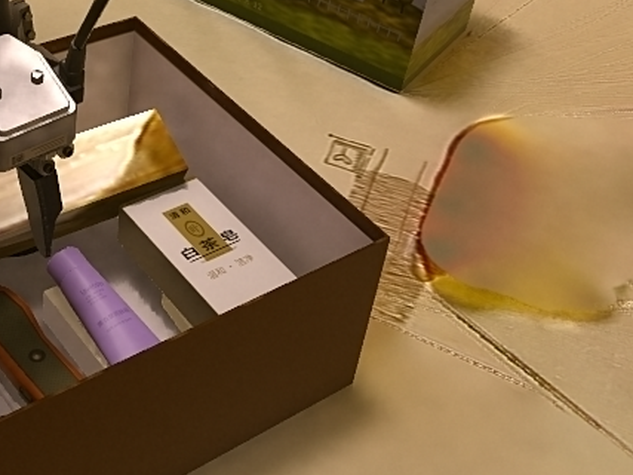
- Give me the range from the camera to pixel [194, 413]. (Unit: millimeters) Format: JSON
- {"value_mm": 577}
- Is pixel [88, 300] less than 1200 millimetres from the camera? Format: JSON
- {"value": true}
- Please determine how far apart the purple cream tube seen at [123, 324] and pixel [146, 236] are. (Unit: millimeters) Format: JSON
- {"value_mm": 60}
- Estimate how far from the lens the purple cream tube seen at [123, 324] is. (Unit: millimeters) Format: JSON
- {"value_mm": 625}
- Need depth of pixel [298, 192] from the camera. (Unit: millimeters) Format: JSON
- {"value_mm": 649}
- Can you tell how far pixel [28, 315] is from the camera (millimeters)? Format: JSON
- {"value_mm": 645}
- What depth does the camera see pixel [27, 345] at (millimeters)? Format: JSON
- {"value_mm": 630}
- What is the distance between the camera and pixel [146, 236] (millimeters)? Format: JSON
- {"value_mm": 659}
